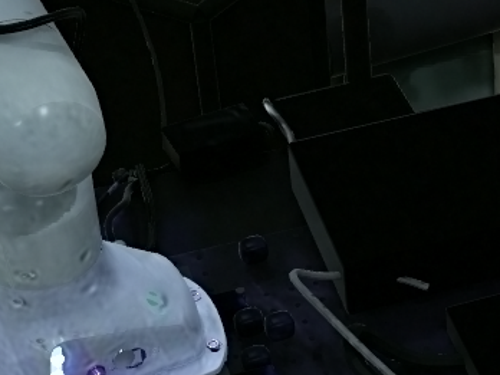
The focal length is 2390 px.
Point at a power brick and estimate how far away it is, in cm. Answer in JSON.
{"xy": [209, 132], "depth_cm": 249.3}
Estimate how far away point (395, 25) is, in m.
3.747
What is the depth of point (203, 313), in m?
2.242
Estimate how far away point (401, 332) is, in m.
2.298
